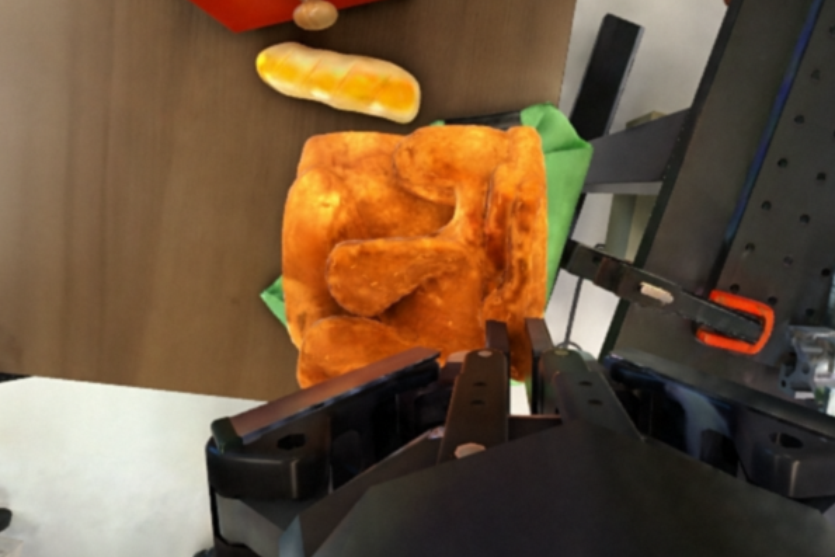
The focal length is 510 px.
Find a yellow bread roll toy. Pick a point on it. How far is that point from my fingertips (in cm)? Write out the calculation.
Where the fingertips would meet: at (515, 346), depth ≈ 18.7 cm
Yellow bread roll toy: at (323, 68), depth ≈ 30.4 cm
Forward = object depth − fingertip depth = 30.4 − 18.7 = 11.7 cm
Right of the fingertips ≈ -10.9 cm
Down from the fingertips ≈ -14.8 cm
Distance = √(forward² + right² + down²) = √(11.7² + (-10.9)² + (-14.8)²) = 21.8 cm
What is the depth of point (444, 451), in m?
0.086
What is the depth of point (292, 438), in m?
0.098
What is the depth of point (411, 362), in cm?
13.0
